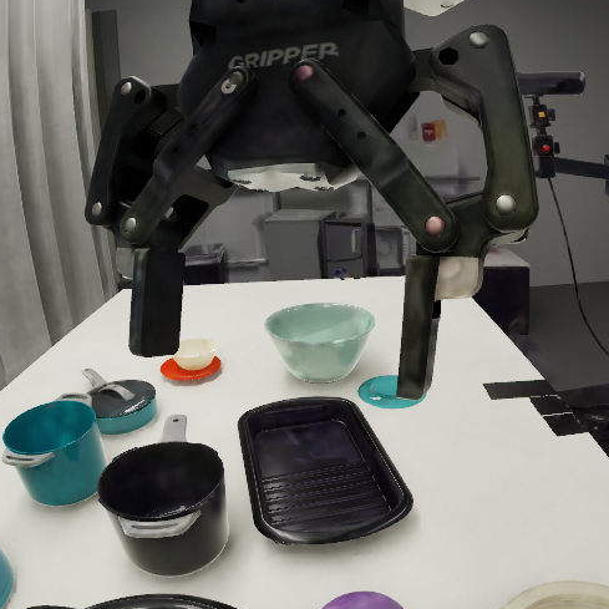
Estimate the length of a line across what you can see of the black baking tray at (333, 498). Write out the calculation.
Physical size ≈ 15.1 cm
Edges: (246, 482), (389, 457)
Size in pixels = √((389 - 246)² + (482 - 457)²) = 145 px
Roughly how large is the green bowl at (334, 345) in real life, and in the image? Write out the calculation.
Physical size ≈ 13.5 cm
Edges: (272, 343), (366, 343)
Size in pixels = 366 - 272 = 94 px
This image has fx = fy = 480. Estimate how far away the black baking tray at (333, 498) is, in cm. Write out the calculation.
Distance = focal length · physical size / size in pixels = 480 · 15.1 / 145 = 50.0 cm
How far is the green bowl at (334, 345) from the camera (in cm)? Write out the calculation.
Distance = focal length · physical size / size in pixels = 480 · 13.5 / 94 = 68.9 cm
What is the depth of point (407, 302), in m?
0.118
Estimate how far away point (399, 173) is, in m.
0.116
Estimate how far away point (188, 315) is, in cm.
105.7
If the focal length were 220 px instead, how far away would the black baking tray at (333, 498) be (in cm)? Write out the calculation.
Distance = focal length · physical size / size in pixels = 220 · 15.1 / 145 = 22.9 cm
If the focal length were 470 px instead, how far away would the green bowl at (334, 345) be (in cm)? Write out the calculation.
Distance = focal length · physical size / size in pixels = 470 · 13.5 / 94 = 67.5 cm
